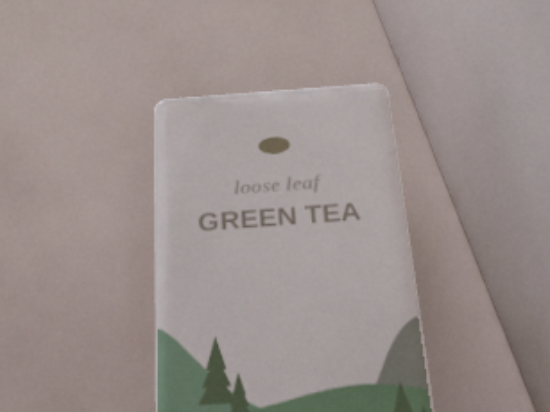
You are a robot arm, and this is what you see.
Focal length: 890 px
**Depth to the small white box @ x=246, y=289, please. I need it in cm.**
19.0 centimeters

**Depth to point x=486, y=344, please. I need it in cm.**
26.0 centimeters

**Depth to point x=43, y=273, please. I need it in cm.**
27.4 centimeters

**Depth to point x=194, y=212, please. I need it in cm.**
19.8 centimeters

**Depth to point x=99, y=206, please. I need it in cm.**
28.3 centimeters

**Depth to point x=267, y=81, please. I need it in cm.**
30.1 centimeters

